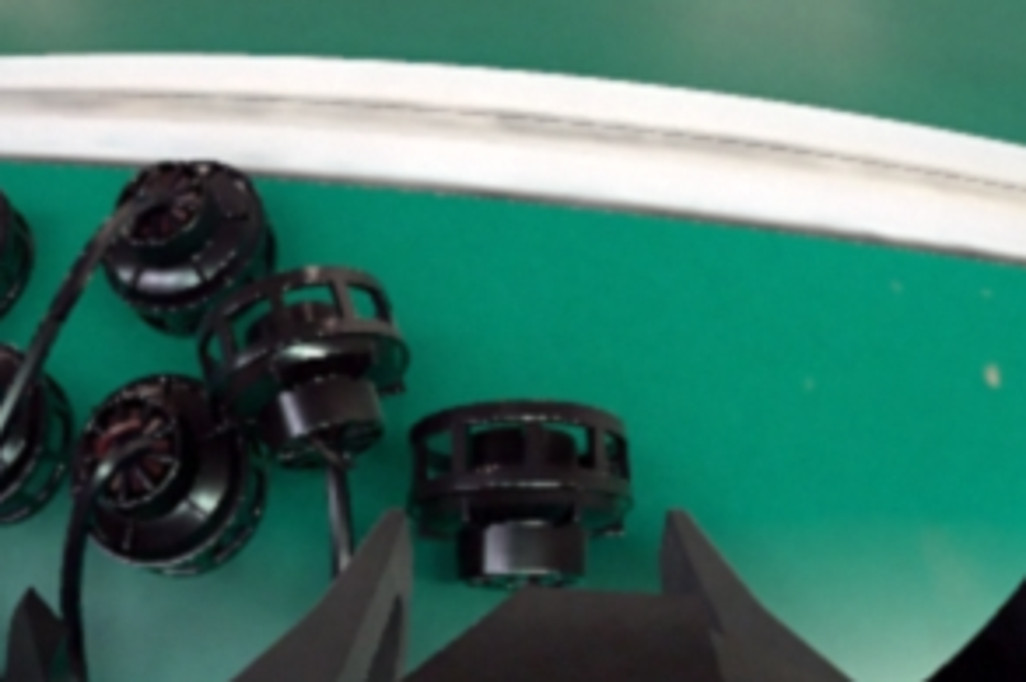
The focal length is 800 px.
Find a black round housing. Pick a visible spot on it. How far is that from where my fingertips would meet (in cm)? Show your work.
Where the fingertips would meet: at (536, 533), depth ≈ 13.7 cm
Black round housing: at (530, 522), depth ≈ 12.1 cm
Ahead = object depth - fingertip depth = 12.1 - 13.7 = -1.6 cm
Right of the fingertips ≈ -0.1 cm
Down from the fingertips ≈ -0.7 cm
Total distance = sqrt(ahead^2 + right^2 + down^2) = sqrt((-1.6)^2 + (-0.1)^2 + (-0.7)^2) = 1.7 cm
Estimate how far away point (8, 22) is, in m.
0.226
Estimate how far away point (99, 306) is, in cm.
17.1
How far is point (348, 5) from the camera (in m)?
0.220
